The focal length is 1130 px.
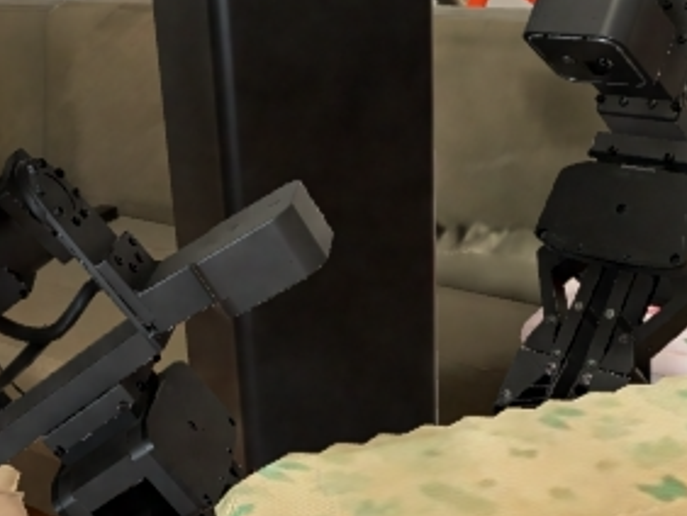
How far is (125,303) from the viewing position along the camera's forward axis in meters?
0.45

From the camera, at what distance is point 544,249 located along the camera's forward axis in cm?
57.2

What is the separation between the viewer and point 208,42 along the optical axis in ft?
2.26

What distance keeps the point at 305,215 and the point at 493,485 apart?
4.93 inches

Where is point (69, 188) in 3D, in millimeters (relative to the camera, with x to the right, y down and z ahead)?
(-113, -29, 466)

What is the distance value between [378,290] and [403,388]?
0.08 m

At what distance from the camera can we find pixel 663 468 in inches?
16.76

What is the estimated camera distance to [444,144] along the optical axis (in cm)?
170.8

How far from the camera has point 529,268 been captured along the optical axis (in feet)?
5.39

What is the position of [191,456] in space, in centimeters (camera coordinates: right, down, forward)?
(-6.4, 8.3, 46.8)

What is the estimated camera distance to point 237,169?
0.70m

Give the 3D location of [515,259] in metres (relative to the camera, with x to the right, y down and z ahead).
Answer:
(0.249, 0.003, 1.656)

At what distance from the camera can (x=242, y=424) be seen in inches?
30.39

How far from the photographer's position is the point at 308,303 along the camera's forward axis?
75.0 centimetres
